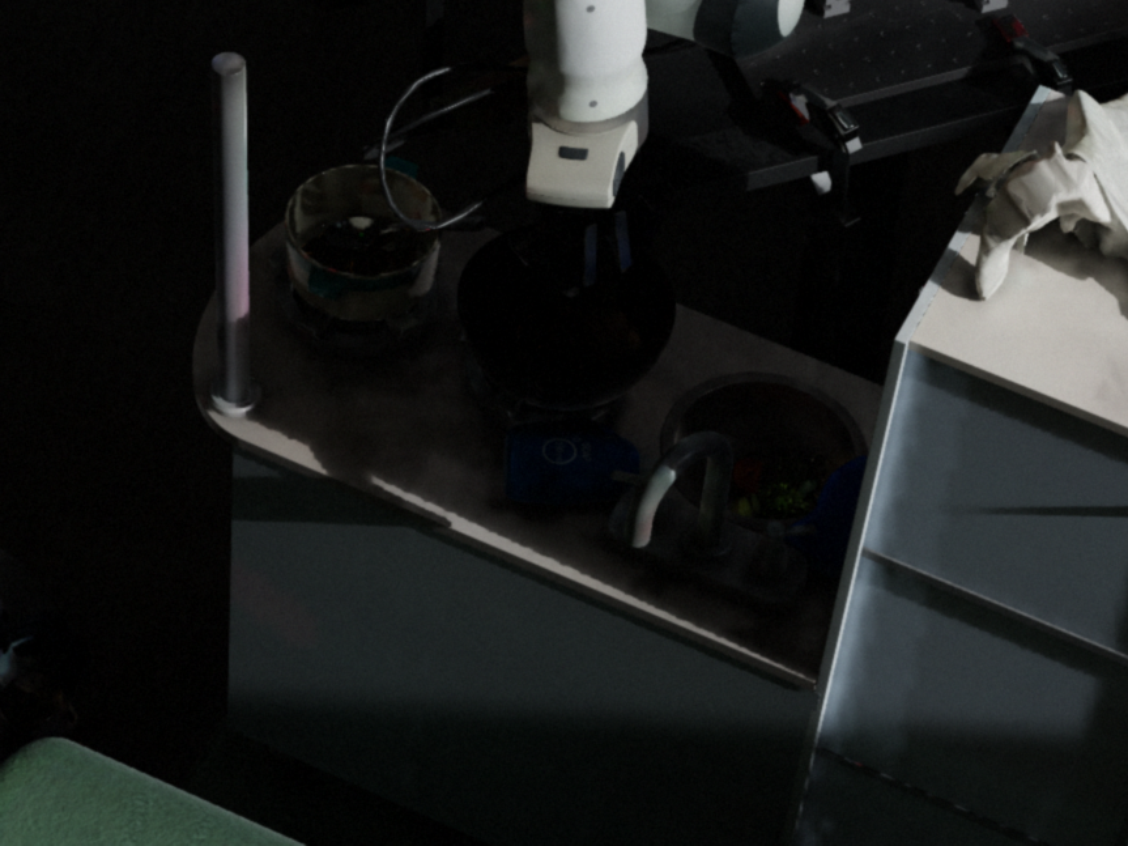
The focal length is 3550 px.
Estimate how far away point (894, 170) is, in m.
3.336
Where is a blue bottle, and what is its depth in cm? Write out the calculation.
Position in the image: (586, 463)
Opposite edges: (503, 462), (639, 462)
Size in pixels = 639 - 503 = 136 px
True size ≈ 10.5 cm
Depth = focal length * true size / size in pixels = 3550 * 10.5 / 136 = 274.1 cm
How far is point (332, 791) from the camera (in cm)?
306.1
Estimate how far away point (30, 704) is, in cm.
308.6
